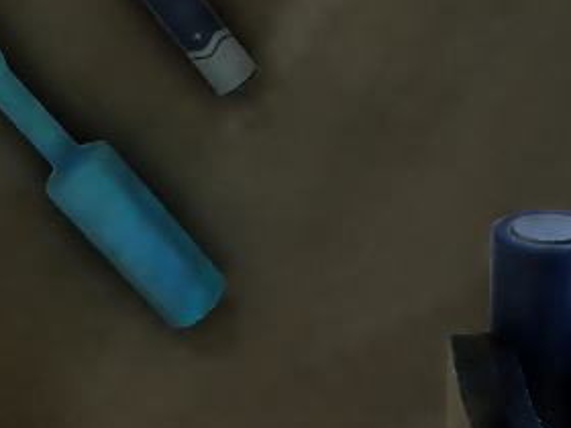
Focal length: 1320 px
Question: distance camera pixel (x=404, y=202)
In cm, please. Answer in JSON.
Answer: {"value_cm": 43.1}

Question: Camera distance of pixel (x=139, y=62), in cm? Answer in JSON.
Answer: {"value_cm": 40.5}

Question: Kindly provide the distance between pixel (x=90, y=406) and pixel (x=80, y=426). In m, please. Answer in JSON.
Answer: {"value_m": 0.008}

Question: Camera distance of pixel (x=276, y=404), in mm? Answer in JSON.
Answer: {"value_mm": 442}

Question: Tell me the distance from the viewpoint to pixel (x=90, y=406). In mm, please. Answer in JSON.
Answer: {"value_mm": 430}

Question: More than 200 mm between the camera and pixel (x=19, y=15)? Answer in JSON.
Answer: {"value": true}

